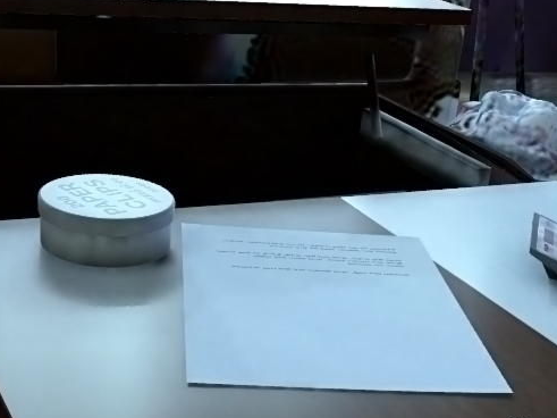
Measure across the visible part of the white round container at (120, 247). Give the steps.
Actual size: about 10.1 cm
Edges: (40, 240), (170, 246)
Size in pixels = sqrt((170 - 40)^2 + (246 - 240)^2) = 130 px
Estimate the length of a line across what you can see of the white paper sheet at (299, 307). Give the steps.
Actual size: about 21.5 cm
Edges: (184, 302), (465, 315)
Size in pixels = sqrt((465 - 184)^2 + (315 - 302)^2) = 281 px
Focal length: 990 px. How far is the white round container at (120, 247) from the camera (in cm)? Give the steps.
Distance = focal length * actual size / size in pixels = 990 * 10.1 / 130 = 76.9 cm
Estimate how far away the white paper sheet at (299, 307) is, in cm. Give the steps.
Distance = focal length * actual size / size in pixels = 990 * 21.5 / 281 = 75.7 cm
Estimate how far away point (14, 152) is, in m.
1.214
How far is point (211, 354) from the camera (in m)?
0.658
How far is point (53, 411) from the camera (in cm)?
57.6
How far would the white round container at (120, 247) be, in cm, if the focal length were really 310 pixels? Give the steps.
Distance = focal length * actual size / size in pixels = 310 * 10.1 / 130 = 24.1 cm
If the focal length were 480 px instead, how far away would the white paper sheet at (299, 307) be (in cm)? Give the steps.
Distance = focal length * actual size / size in pixels = 480 * 21.5 / 281 = 36.7 cm
